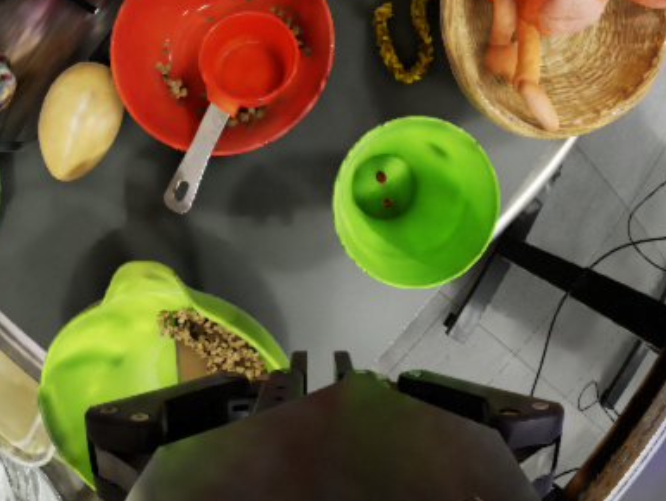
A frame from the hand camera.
* **camera depth of the green cup @ column 456, row 228:** 25.6 cm
* **the yellow knitted strip @ column 378, row 23 distance to camera:** 28.9 cm
* **the tan egg-shaped food @ column 80, row 94 distance from viewpoint:** 23.7 cm
